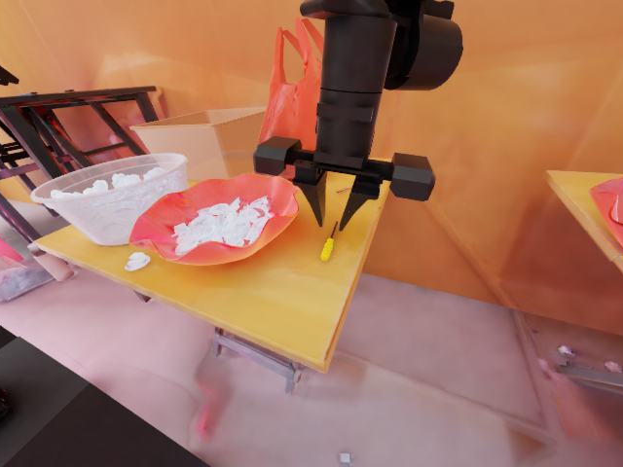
camera depth of the translucent round tub at (111, 220) (m) ... 0.347
depth of the spot at (410, 166) (m) ... 0.214
the spot at (4, 431) distance from lens (m) ... 0.176
farther from viewpoint the spot at (209, 232) vs the spot at (326, 117) ... spot at (209, 232)
depth at the spot at (156, 212) (m) ... 0.348
the spot at (200, 225) z-depth (m) ... 0.343
the spot at (100, 402) ↔ the translucent round tub at (111, 220) distance (m) ... 0.253
